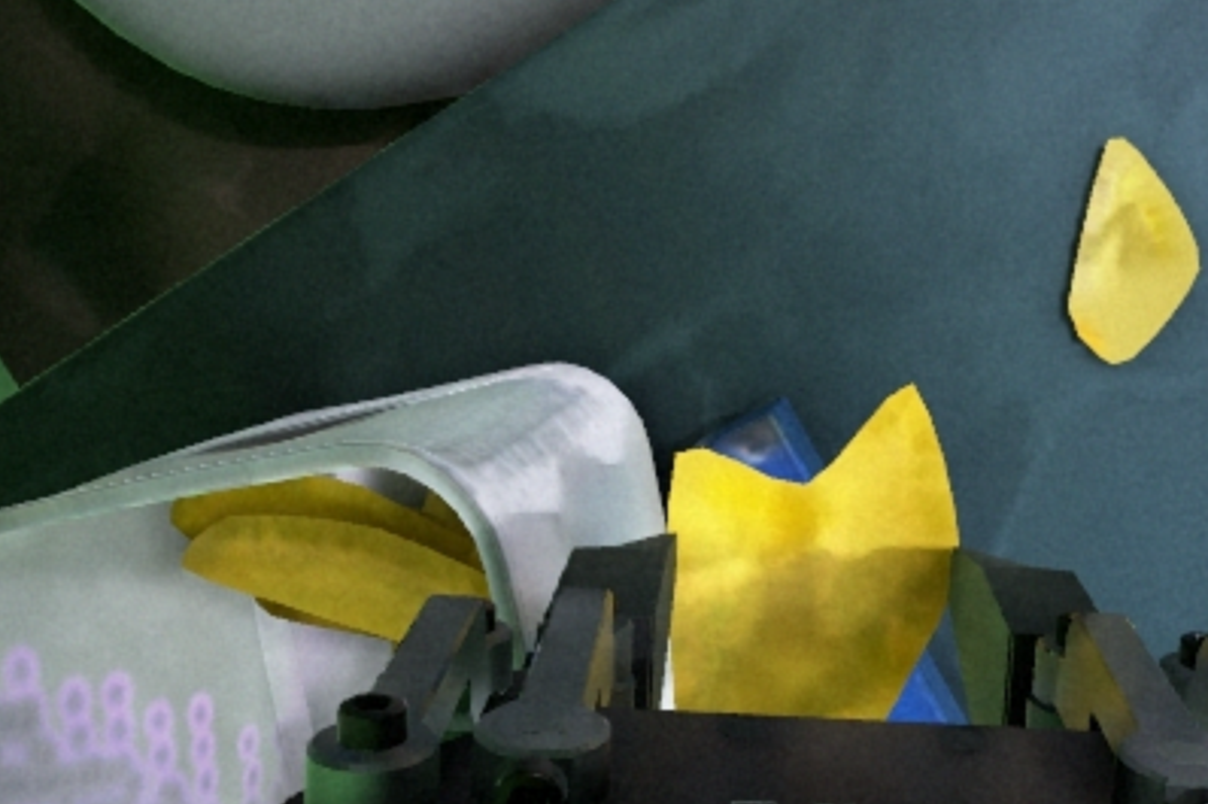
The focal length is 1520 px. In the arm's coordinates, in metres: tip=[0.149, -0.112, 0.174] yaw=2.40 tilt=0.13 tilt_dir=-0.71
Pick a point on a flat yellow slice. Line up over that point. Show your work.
Flat yellow slice: pixel (1142, 219)
Going straight down, the gripper lands at: (869, 390)
Offset right in the picture ~ 0.062 m
Offset up in the picture ~ 0.046 m
Picture right, in the arm's axes = (cos(yaw), sin(yaw)) = (cos(2.40), sin(2.40)) = (-0.737, 0.675)
Picture up, in the arm's axes = (-sin(yaw), cos(yaw)) = (-0.675, -0.737)
Move = offset right * picture right + offset up * picture up = 0.062 * (-0.737, 0.675) + 0.046 * (-0.675, -0.737) = (-0.077, 0.008) m
Target = tip + move = (0.149, -0.112) + (-0.077, 0.008) = (0.072, -0.104) m
Distance to move = sqrt((-0.077)**2 + 0.008**2) = 0.077 m
Lined up before moving (within 0.02 m)? 0.077 >= 0.02, so no
